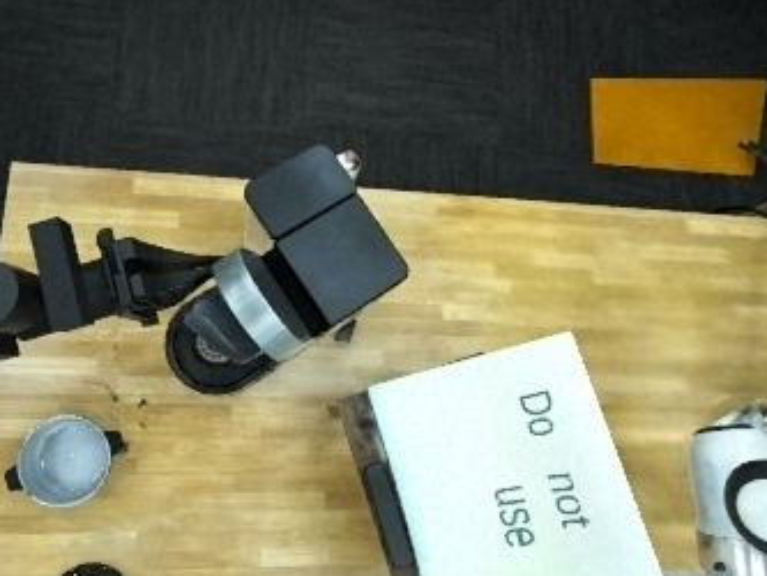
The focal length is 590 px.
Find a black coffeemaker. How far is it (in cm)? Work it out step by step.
Position in the image: (298, 268)
Opposite edges: (170, 365), (381, 227)
Size in the image = sqrt((381 - 170)^2 + (365 - 227)^2) = 252 px
Actual size ≈ 29.3 cm
Depth = focal length * actual size / size in the image = 590 * 29.3 / 252 = 68.6 cm
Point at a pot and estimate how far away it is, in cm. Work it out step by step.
Position in the image: (58, 457)
Opposite edges: (25, 438), (103, 482)
Size in the image = sqrt((103 - 25)^2 + (482 - 438)^2) = 90 px
Actual size ≈ 12.5 cm
Depth = focal length * actual size / size in the image = 590 * 12.5 / 90 = 81.9 cm
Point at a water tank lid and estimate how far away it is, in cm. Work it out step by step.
Position in the image: (295, 194)
Opposite edges: (256, 215), (341, 163)
Size in the image = sqrt((341 - 256)^2 + (215 - 163)^2) = 100 px
Actual size ≈ 12.2 cm
Depth = focal length * actual size / size in the image = 590 * 12.2 / 100 = 72.0 cm
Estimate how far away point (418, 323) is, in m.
1.004
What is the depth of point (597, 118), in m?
1.970
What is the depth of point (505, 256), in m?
1.054
